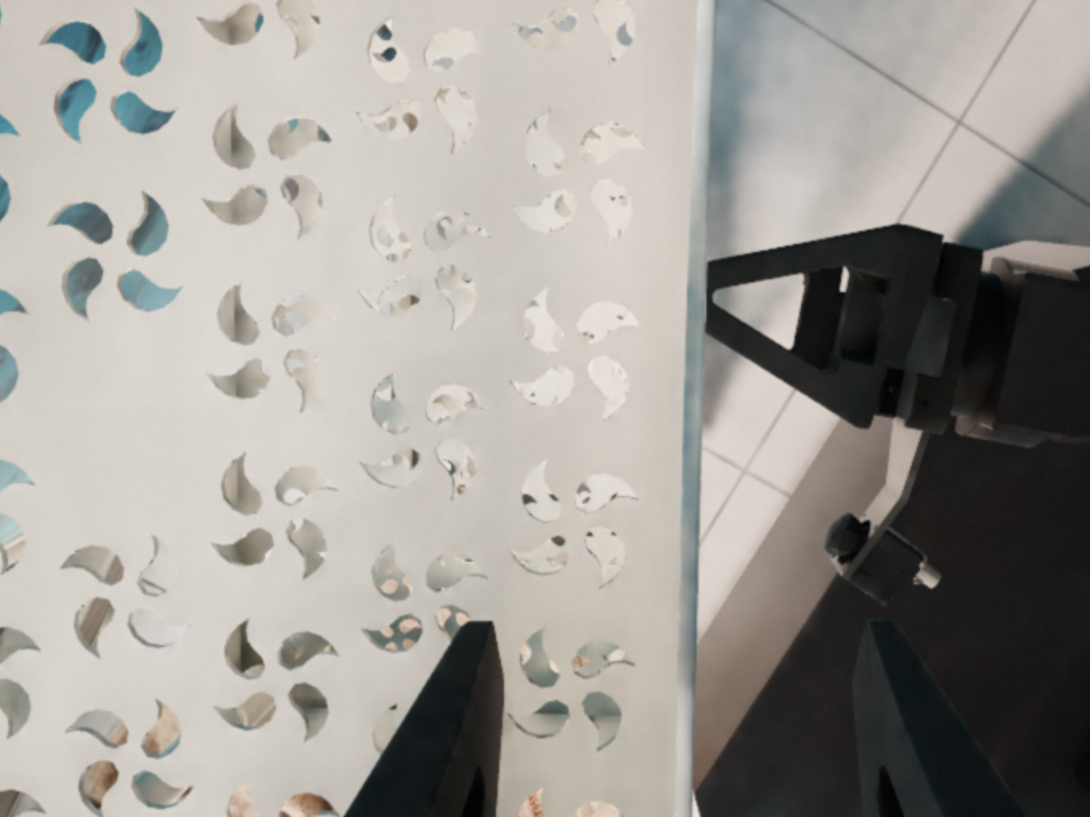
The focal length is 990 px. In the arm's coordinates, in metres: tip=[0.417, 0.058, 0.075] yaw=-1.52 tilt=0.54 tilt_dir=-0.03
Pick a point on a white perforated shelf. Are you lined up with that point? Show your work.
White perforated shelf: at (166, 437)
Where the gripper would land: (662, 524)
Offset right in the picture ≈ -0.080 m
Offset up in the picture ≈ 0.014 m
Picture right, in the arm's axes = (cos(yaw), sin(yaw)) = (cos(-1.52), sin(-1.52)) = (0.051, -0.999)
Picture up, in the arm's axes = (-sin(yaw), cos(yaw)) = (0.999, 0.051)
Move = offset right × picture right + offset up × picture up = -0.080 × (0.051, -0.999) + 0.014 × (0.999, 0.051) = (0.010, 0.081) m
New position = tip + move = (0.417, 0.058) + (0.010, 0.081) = (0.427, 0.139) m
Distance to move = √(0.010² + 0.081²) = 0.082 m
Lined up (within 0.02 m)? 0.082 ≥ 0.02, so no
